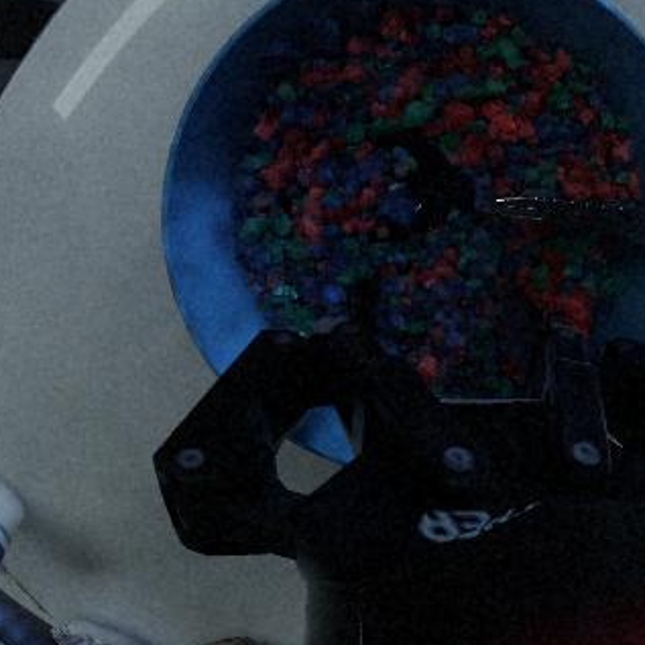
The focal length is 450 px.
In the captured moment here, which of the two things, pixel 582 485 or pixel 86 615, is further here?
pixel 86 615

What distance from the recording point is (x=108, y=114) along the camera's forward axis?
17.7 centimetres

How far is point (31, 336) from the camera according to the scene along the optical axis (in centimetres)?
23.7

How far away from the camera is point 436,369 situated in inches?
6.94

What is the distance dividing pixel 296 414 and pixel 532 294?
0.104m

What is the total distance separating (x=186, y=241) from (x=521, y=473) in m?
0.115

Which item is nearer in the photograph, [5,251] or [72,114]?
[72,114]

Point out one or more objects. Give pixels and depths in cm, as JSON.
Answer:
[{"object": "blue bowl", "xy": [222, 304], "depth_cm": 15.6}]

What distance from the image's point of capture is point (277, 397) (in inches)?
4.89

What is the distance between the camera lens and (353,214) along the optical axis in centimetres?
15.9

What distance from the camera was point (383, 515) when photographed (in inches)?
2.80

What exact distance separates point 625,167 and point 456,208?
0.065 meters

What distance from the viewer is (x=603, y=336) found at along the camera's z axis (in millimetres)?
152

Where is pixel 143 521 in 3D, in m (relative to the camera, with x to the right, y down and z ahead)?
(-0.136, 0.150, 0.302)

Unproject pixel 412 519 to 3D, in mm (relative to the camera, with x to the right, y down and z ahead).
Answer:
(15, 33, 69)

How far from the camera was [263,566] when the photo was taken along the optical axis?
30.9cm

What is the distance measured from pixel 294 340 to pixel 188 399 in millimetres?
144

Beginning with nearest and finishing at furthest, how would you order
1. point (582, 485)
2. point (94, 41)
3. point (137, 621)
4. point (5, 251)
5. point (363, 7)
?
point (582, 485)
point (363, 7)
point (94, 41)
point (5, 251)
point (137, 621)
